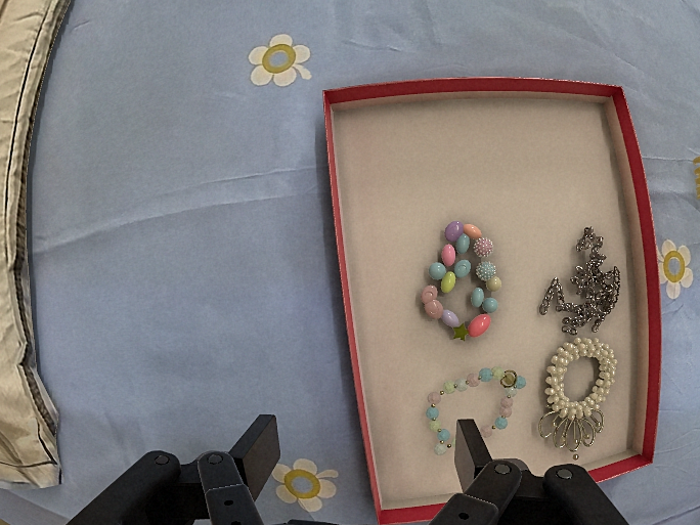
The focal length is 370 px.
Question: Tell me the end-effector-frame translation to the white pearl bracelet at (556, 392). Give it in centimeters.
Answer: Right 12.0 cm / down 1.4 cm / forward 7.0 cm

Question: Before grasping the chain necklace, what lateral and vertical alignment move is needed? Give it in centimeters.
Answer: Right 14.4 cm / up 4.3 cm

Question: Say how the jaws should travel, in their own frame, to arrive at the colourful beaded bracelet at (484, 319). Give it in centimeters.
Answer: Right 6.7 cm / up 3.6 cm / forward 7.2 cm

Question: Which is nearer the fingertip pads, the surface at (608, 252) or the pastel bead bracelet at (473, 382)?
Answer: The pastel bead bracelet at (473, 382)

